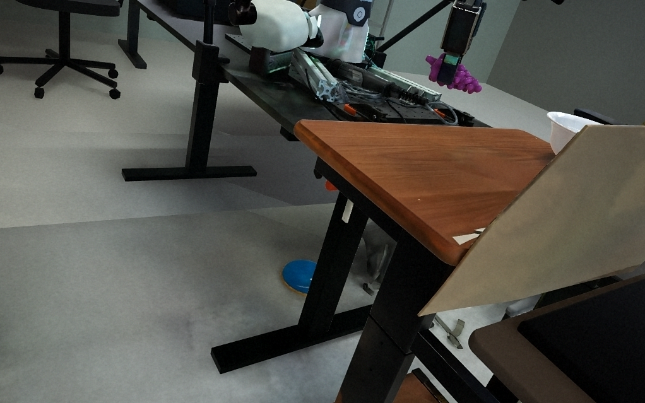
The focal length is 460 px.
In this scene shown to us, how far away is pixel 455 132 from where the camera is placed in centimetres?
85.9

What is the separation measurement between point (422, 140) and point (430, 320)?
12.42 inches

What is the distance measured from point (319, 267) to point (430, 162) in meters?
0.61

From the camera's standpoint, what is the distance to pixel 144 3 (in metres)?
1.46

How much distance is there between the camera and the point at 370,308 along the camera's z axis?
147.7 centimetres

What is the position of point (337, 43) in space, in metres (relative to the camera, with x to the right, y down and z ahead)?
(0.035, -0.372, 1.089)

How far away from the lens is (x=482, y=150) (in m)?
0.80

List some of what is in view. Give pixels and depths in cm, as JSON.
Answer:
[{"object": "thin beige panel", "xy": [527, 241], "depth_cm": 49.9}, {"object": "grey cable", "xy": [376, 98], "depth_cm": 100.4}]

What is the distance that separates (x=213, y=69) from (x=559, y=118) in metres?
0.72

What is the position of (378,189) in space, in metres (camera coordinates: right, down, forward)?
(0.066, -0.014, 0.547)

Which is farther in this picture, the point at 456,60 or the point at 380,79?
the point at 380,79

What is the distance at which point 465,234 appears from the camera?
49.3cm

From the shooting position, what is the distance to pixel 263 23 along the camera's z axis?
0.94m

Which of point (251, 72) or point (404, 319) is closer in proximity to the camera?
point (404, 319)

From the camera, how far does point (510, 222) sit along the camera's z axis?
1.440ft

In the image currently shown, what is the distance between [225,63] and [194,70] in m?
0.07

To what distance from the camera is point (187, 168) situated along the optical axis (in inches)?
78.30
